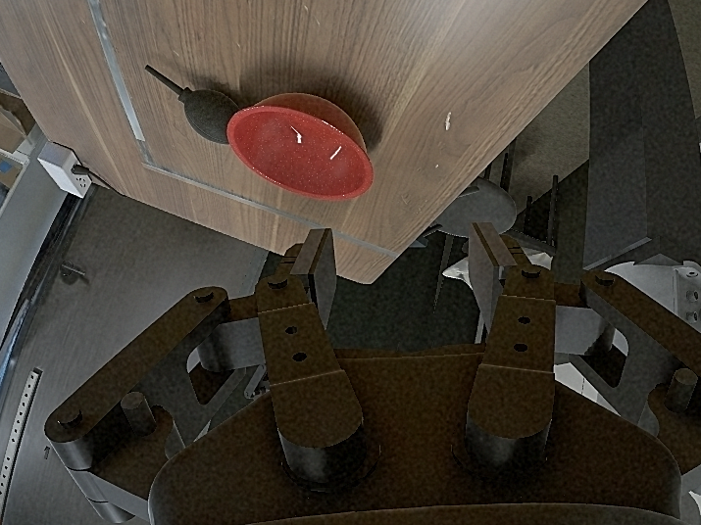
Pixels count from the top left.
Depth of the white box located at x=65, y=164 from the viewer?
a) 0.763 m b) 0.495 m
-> a) 0.763 m
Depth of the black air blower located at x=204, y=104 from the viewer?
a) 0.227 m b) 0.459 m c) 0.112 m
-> b) 0.459 m
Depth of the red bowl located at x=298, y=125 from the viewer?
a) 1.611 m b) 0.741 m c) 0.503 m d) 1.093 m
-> c) 0.503 m
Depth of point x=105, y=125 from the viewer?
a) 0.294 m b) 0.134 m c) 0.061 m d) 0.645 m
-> d) 0.645 m
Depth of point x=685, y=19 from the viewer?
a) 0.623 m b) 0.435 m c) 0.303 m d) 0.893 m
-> d) 0.893 m
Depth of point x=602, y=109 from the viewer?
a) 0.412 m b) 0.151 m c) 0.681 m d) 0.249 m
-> c) 0.681 m
